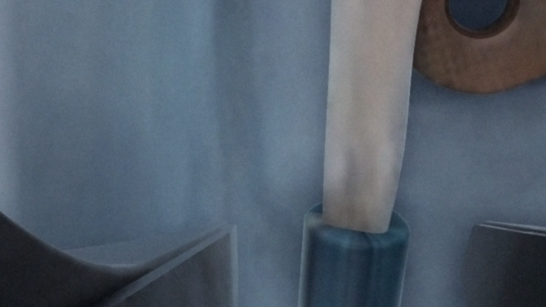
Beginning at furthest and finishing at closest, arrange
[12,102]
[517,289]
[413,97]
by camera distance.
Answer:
[413,97] → [517,289] → [12,102]

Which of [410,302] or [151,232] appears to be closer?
[151,232]

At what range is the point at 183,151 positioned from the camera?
0.103 m

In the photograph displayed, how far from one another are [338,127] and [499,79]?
0.028m

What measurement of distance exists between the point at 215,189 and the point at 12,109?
5.3 centimetres

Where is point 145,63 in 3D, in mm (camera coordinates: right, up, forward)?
(-15, 11, 86)

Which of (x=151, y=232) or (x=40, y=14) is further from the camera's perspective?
(x=151, y=232)

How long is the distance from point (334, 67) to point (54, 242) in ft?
0.124

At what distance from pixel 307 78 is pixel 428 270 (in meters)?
0.038

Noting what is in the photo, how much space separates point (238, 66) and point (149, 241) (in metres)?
0.053

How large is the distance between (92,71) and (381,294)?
1.96 inches

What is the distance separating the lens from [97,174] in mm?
81

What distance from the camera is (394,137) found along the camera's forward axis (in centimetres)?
8.9

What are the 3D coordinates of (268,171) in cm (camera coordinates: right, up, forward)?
(-0.1, -0.3, 11.8)

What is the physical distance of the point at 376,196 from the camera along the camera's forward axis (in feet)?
0.306

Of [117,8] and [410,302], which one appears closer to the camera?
[117,8]

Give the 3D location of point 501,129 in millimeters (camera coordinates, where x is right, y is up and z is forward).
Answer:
(36, 4, 112)

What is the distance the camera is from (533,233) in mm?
81

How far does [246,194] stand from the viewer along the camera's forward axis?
11.8 cm

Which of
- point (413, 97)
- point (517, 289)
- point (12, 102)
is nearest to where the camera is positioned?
point (12, 102)

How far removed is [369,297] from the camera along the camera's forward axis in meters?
0.098

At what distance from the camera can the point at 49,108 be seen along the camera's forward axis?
0.069m

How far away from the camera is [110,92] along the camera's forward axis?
7.9 centimetres
